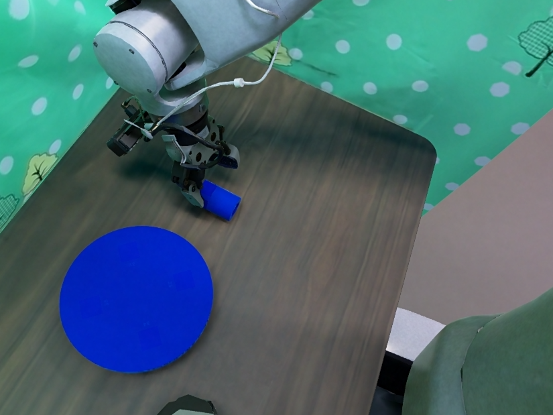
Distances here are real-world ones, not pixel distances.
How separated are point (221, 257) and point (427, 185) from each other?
1.376 ft

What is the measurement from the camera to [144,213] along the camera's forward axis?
66.2cm

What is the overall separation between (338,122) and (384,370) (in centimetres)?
67.0

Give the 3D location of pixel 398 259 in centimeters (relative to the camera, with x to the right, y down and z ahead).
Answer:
(20.7, 9.0, 71.9)

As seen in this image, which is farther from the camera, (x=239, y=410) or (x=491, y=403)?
(x=239, y=410)

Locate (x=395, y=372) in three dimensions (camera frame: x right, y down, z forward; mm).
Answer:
(304, 424, 1077)

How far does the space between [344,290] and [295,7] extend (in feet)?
1.445

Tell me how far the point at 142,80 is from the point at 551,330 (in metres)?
0.437

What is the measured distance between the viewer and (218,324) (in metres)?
0.609

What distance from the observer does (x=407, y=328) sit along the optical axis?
108.2 centimetres

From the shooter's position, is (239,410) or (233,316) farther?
(233,316)

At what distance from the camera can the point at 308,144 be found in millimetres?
790

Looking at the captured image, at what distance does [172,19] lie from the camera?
0.415m

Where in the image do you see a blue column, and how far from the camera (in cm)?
(224, 204), 65.2 cm

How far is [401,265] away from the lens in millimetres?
715

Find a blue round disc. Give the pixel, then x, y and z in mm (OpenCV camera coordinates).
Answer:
[158, 291], at (-162, 116, 565)

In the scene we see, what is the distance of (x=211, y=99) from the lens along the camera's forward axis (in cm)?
79.1

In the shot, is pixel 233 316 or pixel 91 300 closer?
pixel 91 300

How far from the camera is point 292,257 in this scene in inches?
26.79
